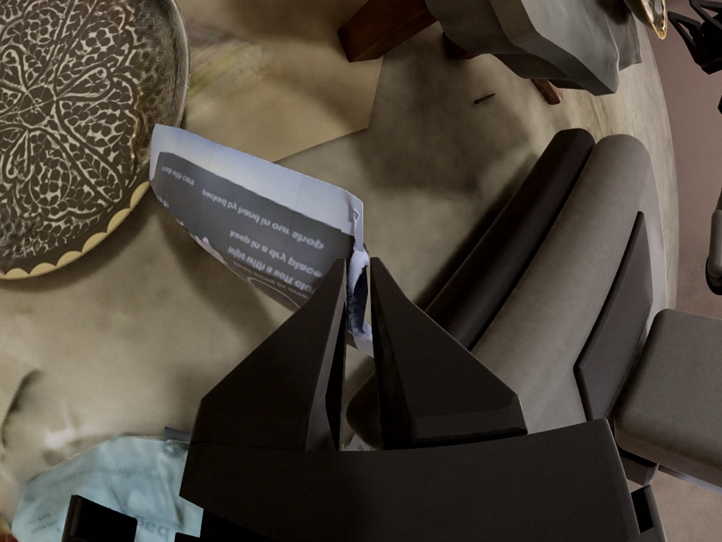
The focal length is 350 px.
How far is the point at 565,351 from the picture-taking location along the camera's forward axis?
0.225 meters

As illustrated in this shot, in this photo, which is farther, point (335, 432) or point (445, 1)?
point (445, 1)

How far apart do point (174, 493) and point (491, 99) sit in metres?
0.589

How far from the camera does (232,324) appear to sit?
0.981ft

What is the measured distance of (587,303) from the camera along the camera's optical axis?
0.237 meters

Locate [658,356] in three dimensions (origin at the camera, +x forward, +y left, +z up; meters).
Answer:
(0.271, -0.326, -0.094)

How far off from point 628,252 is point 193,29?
0.456 metres

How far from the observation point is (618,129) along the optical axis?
2.284ft

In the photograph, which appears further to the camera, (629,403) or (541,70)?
(629,403)

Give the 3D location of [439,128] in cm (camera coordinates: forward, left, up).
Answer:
(38.8, -9.5, 17.3)

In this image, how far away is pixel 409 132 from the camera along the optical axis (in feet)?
1.204

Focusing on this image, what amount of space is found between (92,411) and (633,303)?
54.4 centimetres

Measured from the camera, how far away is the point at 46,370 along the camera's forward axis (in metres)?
0.211

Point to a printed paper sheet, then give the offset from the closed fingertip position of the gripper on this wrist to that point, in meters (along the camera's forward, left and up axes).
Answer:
[197,184], offset (0.033, 0.080, 0.043)

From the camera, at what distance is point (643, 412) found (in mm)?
246

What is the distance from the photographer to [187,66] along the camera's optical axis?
207 mm

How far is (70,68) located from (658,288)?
731 mm

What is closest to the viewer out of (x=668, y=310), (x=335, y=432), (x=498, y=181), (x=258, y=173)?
(x=335, y=432)
